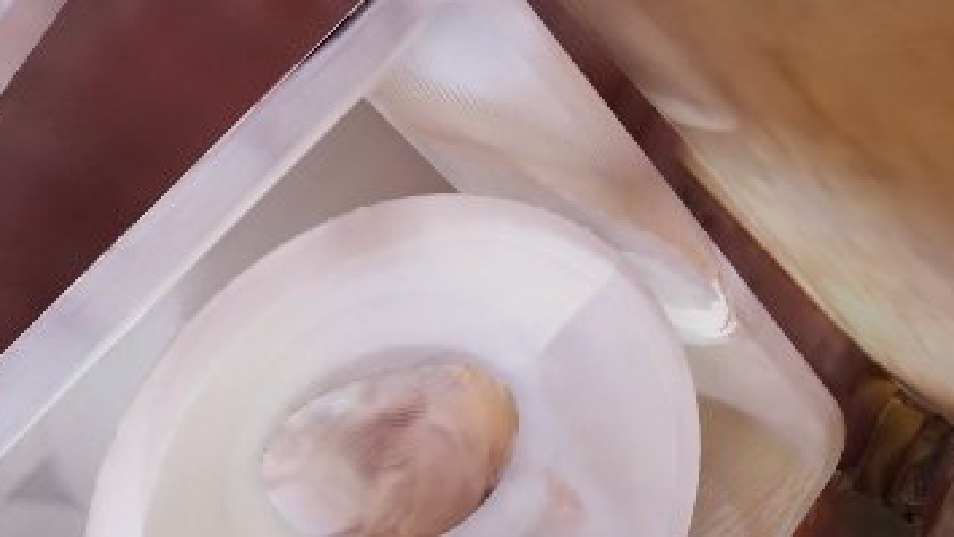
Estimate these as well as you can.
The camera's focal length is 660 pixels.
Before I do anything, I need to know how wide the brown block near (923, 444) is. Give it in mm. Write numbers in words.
one hundred ten millimetres

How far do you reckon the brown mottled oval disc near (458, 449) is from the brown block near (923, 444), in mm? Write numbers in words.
eight hundred one millimetres

